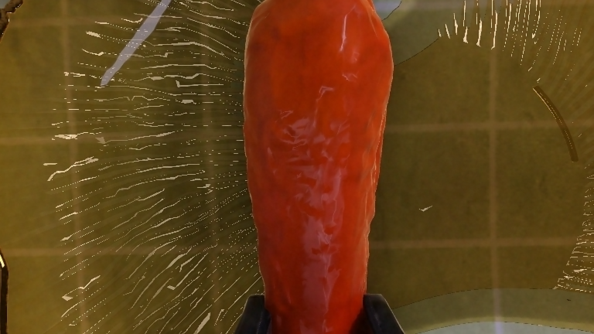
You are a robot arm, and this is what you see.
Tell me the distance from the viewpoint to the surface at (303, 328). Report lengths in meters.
0.108m
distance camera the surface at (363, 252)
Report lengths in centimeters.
11.3cm
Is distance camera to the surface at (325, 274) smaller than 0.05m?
no
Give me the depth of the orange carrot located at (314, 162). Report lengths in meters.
0.100m
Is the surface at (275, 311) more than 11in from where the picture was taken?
no
